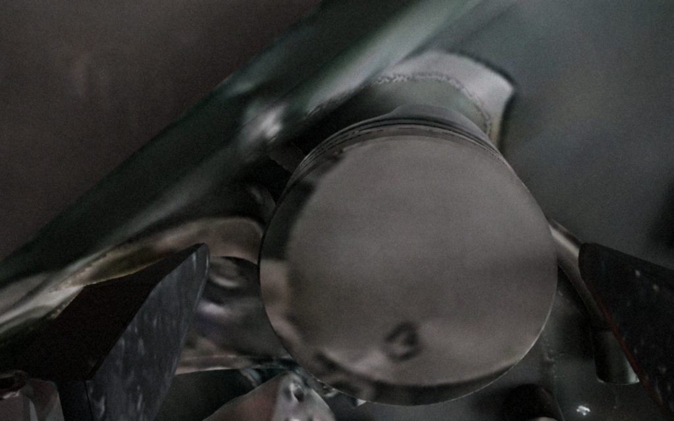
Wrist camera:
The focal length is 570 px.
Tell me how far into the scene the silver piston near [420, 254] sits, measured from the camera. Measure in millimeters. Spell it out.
one hundred seventeen millimetres
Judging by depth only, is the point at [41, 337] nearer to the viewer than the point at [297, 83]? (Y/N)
Y
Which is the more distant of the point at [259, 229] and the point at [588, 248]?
the point at [259, 229]
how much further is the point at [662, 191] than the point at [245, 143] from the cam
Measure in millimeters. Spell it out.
thirty-nine millimetres
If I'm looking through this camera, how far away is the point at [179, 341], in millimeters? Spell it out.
one hundred eight millimetres
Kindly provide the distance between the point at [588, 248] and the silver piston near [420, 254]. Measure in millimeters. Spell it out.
thirty-eight millimetres
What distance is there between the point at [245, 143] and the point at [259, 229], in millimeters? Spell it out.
twenty-seven millimetres
